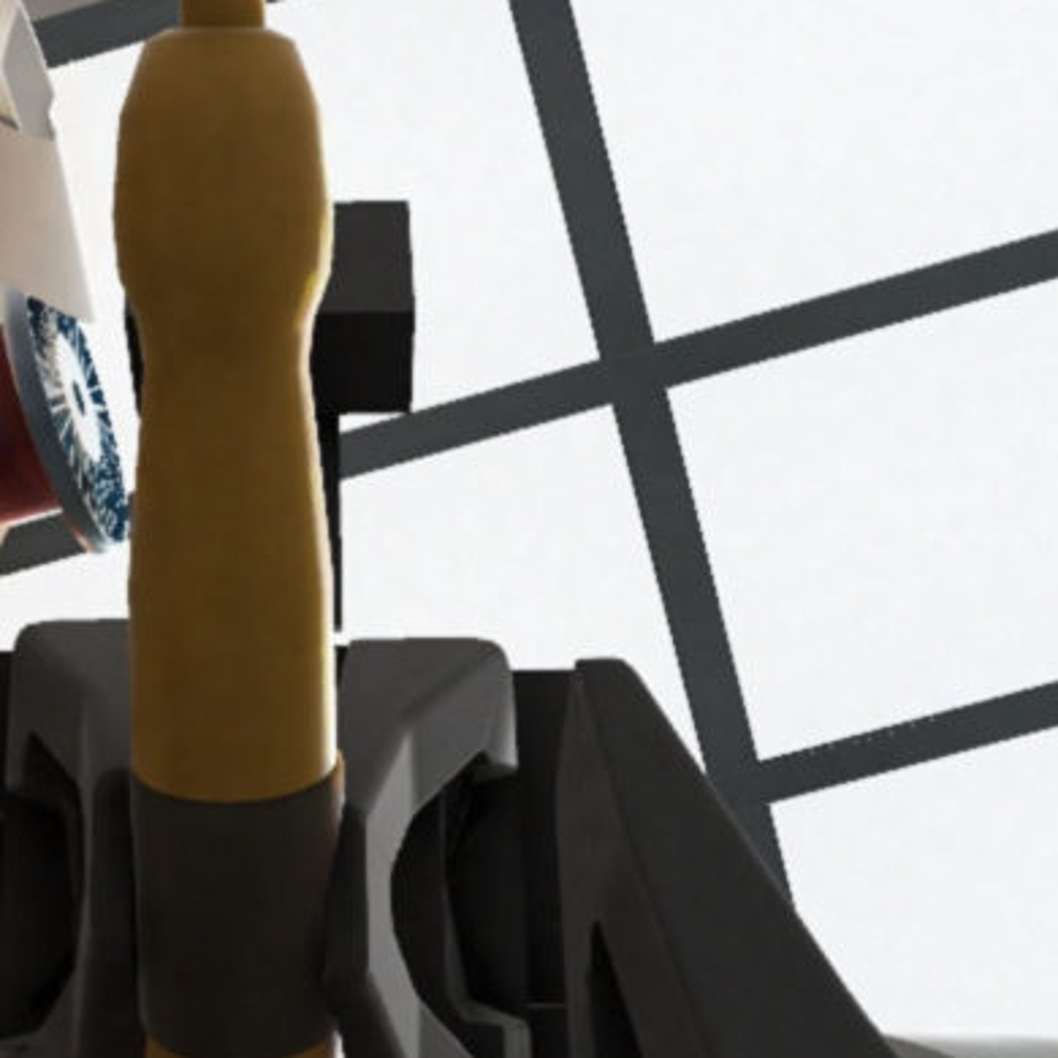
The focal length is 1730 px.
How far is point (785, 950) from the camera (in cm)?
7.7
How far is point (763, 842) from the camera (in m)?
1.976
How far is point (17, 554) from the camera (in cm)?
188.5
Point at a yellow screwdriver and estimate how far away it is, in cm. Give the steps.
Location: (253, 752)
Endpoints: (139, 447), (317, 443)
Size in pixels = √((317 − 139)² + (447 − 443)²) = 178 px
Physical size ≈ 1.4 cm
Distance = focal length × physical size / size in pixels = 1730 × 1.4 / 178 = 13.6 cm
